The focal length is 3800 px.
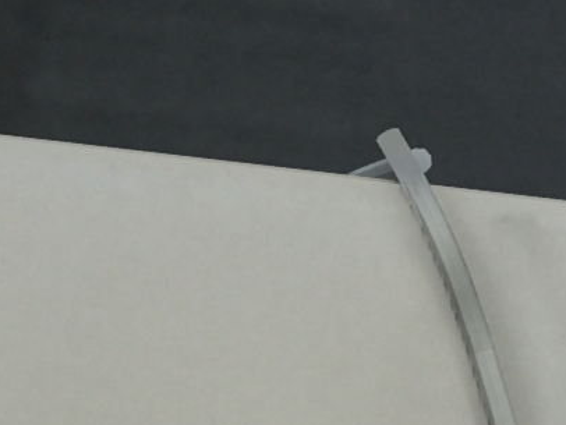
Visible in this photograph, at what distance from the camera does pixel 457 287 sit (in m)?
0.539

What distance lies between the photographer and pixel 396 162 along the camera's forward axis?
54.7cm

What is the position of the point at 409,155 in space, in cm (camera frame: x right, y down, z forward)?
(1.8, -0.8, 54.7)

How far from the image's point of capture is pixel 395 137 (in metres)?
0.548

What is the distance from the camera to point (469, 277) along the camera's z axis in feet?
1.770

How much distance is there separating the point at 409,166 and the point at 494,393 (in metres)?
0.037

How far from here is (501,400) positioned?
1.749 feet

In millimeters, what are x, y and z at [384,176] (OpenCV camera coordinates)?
(15, -5, 563)

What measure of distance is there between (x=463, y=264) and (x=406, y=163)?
0.70 inches

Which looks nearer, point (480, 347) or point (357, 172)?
point (480, 347)

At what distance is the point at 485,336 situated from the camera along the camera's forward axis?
53.6 centimetres

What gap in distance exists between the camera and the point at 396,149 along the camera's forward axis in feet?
1.796

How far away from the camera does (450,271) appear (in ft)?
1.771

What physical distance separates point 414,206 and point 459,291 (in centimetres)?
1.5

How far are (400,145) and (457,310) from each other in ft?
0.086

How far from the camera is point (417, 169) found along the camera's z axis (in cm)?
54.7

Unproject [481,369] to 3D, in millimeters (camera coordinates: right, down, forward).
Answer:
(28, 22, 535)
